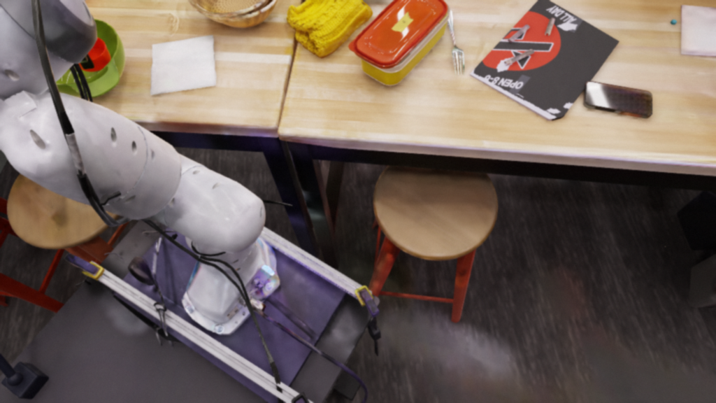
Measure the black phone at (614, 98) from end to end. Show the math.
True size ≈ 14.0 cm
Endpoints: (583, 93), (652, 105)
Size in the image = √((652 − 583)² + (105 − 93)²) = 70 px
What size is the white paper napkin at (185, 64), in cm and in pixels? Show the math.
True size ≈ 14.9 cm
Endpoints: (151, 69), (214, 60)
Size in the image = √((214 − 151)² + (69 − 60)²) = 64 px
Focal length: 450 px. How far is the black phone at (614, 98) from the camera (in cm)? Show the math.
Depth = focal length × true size ÷ size in the image = 450 × 14.0 ÷ 70 = 90.0 cm
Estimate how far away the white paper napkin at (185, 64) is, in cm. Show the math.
Depth = focal length × true size ÷ size in the image = 450 × 14.9 ÷ 64 = 104.8 cm
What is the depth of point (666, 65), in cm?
100.5
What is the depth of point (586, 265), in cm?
181.8
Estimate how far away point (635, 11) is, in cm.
108.0
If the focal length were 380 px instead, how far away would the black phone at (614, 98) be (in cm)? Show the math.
Depth = focal length × true size ÷ size in the image = 380 × 14.0 ÷ 70 = 76.0 cm
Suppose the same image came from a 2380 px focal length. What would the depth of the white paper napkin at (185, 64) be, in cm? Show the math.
Depth = focal length × true size ÷ size in the image = 2380 × 14.9 ÷ 64 = 554.1 cm
